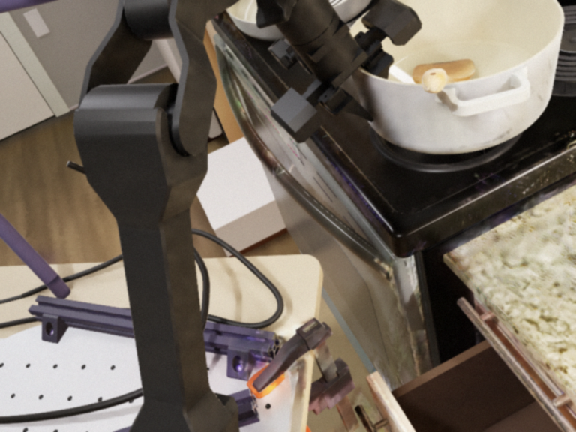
<question>How much is the distance from point x=367, y=194 to the wooden spatula at x=430, y=77? [millimetres]</question>
<answer>209</answer>
<question>Need to know the nearer one: the wooden spatula at x=430, y=77 or point x=553, y=260.</question>
<answer>wooden spatula at x=430, y=77</answer>
<question>Which object, point x=190, y=234 or point x=47, y=379, has more distance to the camera?</question>
<answer>point x=47, y=379</answer>
